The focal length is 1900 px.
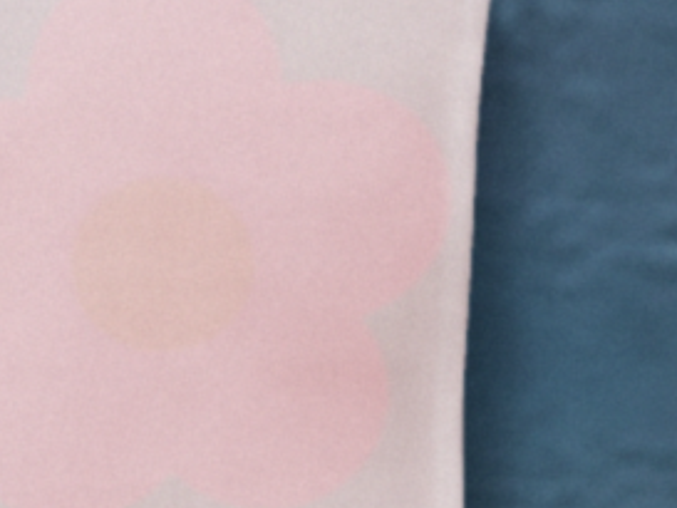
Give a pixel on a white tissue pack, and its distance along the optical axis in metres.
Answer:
(199, 415), 0.171 metres

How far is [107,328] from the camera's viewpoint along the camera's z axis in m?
0.168

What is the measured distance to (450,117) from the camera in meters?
0.166

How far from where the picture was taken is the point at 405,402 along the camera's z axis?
6.79 inches

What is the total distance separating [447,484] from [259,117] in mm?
39

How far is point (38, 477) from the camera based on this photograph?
0.171m

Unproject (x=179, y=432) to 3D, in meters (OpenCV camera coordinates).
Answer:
(-0.014, 0.016, 0.171)

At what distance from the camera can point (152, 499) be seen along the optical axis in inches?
6.79

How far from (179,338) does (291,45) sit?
2.8 centimetres

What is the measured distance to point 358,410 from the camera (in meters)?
0.172

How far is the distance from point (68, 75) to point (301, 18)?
2.0cm

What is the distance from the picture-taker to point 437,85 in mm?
165

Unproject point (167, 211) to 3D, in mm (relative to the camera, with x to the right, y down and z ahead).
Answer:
(-15, -4, 165)

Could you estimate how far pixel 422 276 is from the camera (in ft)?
0.555
